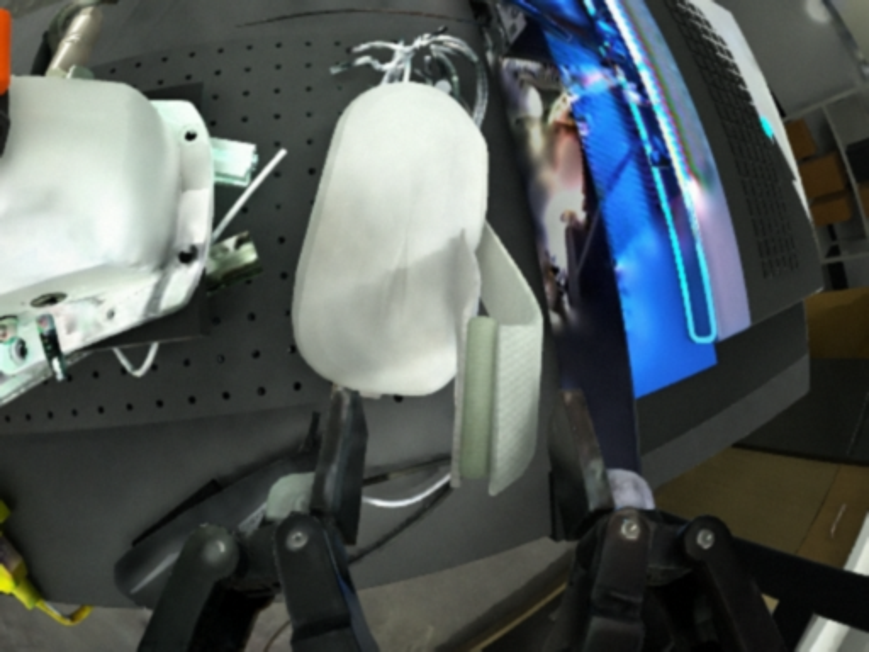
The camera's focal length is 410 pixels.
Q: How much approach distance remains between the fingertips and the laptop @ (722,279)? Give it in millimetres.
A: about 136 millimetres
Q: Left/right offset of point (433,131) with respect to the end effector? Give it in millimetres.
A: left 7 millimetres
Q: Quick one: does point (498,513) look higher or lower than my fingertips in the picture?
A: lower
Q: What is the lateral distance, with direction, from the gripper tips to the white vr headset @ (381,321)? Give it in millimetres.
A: left 35 millimetres
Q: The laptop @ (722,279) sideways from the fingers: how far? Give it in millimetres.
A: right 205 millimetres
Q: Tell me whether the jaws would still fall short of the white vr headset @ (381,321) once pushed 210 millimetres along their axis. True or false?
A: false
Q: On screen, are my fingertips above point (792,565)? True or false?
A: true
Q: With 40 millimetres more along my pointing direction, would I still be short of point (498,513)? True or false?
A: true
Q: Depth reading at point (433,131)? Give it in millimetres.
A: about 202 millimetres
